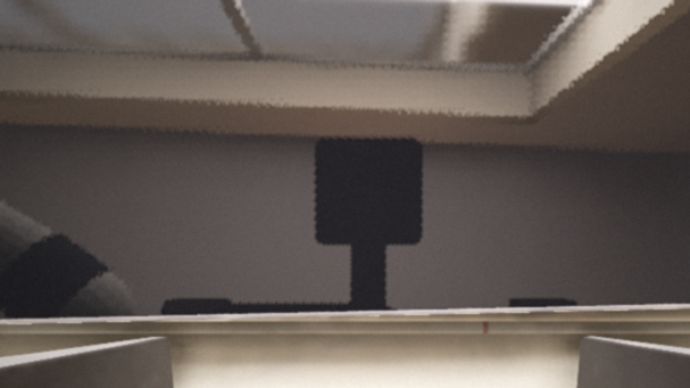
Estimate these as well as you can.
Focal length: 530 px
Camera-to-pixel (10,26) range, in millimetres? approx. 103 millimetres
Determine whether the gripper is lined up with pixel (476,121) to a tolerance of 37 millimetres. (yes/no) no
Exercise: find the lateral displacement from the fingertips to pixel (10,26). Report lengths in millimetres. left: 71 millimetres
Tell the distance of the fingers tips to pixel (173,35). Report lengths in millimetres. approx. 76 millimetres
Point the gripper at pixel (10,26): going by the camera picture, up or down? up
